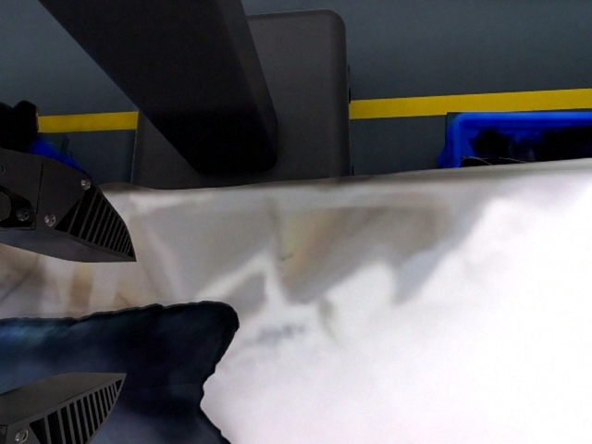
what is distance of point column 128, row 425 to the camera ~26.5 centimeters
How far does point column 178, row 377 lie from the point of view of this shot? ~25.4 centimeters
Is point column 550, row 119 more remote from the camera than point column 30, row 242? yep
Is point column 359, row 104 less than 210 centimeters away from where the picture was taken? yep
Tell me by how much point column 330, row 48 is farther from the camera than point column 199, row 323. ~60.1 centimeters
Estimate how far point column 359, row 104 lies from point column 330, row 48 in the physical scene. ~26.0 centimeters
